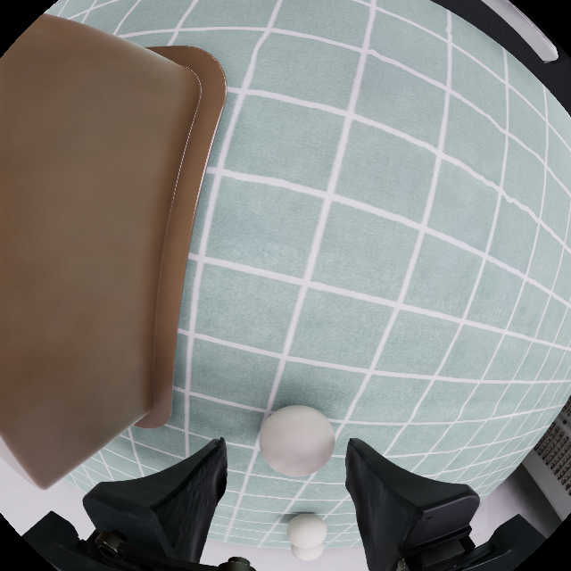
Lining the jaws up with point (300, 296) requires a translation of 0.7 centimeters right and 8.0 centimeters up.
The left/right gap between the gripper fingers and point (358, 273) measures 3.4 centimeters right.
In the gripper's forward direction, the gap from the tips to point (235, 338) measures 1.7 centimeters.
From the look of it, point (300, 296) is 11.3 centimeters from the camera.
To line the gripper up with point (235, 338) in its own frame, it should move 2.3 centimeters left and 5.9 centimeters up.
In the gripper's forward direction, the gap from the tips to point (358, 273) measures 0.6 centimeters.
